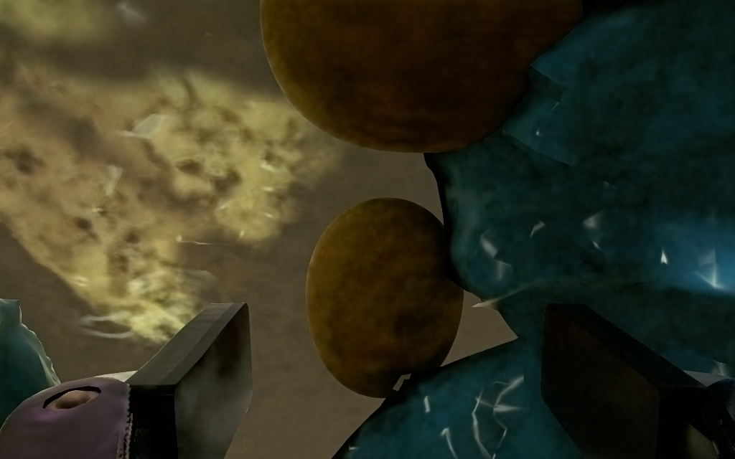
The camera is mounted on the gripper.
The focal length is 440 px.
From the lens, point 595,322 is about 79 millimetres away.
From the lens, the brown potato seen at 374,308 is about 111 millimetres away.
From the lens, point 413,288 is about 111 millimetres away.
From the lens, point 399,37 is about 79 millimetres away.
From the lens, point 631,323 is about 101 millimetres away.
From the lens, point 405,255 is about 109 millimetres away.
